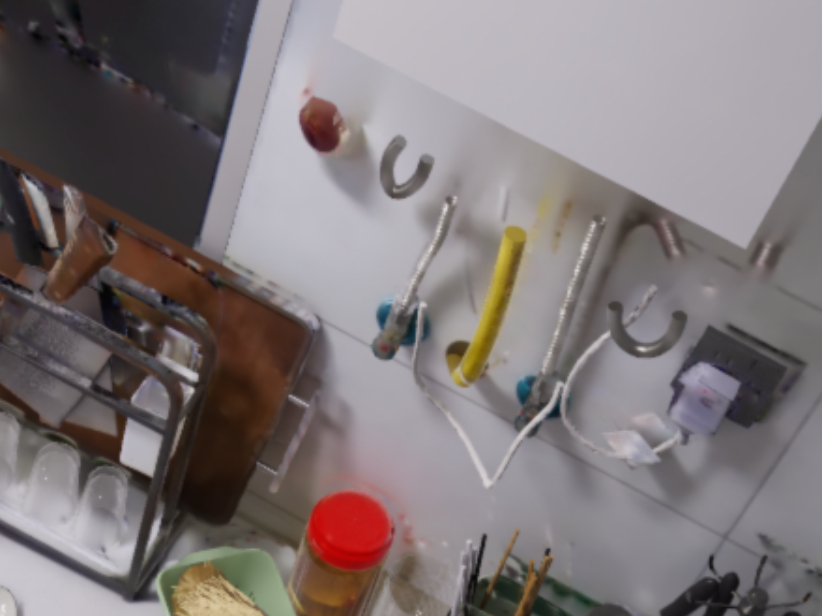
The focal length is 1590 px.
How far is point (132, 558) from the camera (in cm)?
165.6
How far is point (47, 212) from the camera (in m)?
1.410
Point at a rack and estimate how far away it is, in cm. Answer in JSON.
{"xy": [145, 440], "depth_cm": 149.7}
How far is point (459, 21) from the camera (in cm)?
109.4
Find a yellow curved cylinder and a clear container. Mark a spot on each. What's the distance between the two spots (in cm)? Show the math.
Yellow curved cylinder: pixel (506, 276), depth ≈ 132.6 cm
Clear container: pixel (51, 461), depth ≈ 162.8 cm
Gap in the image plane ≈ 50.0 cm
Depth gap = 162.8 − 132.6 = 30.2 cm
Straight-line distance = √(gap in the image plane² + depth gap²) = √(50.0² + 30.2²) = 58.4 cm
